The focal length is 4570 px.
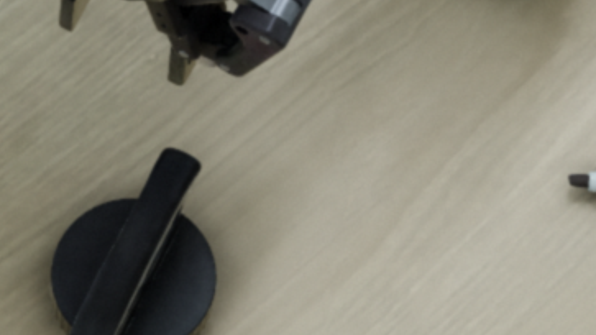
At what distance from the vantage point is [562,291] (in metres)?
1.905

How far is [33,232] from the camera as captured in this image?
189.8cm

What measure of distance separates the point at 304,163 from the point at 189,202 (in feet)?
0.169

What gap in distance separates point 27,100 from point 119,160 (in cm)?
4.6

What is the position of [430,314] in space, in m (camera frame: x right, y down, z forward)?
(0.055, 0.061, 1.898)

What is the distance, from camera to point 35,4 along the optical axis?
76.08 inches

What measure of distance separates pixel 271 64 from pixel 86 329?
16.8 cm

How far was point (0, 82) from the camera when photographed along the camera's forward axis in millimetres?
1919

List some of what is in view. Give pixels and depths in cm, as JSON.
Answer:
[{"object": "black lid", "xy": [114, 309], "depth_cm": 182.3}]

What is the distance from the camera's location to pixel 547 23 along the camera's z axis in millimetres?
1945

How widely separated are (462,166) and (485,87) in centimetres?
3.7

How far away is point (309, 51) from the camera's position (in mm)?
1934

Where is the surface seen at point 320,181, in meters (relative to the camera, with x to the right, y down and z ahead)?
(0.010, 0.006, 1.914)

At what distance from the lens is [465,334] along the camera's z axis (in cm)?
189.6

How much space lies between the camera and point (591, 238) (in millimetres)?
1914
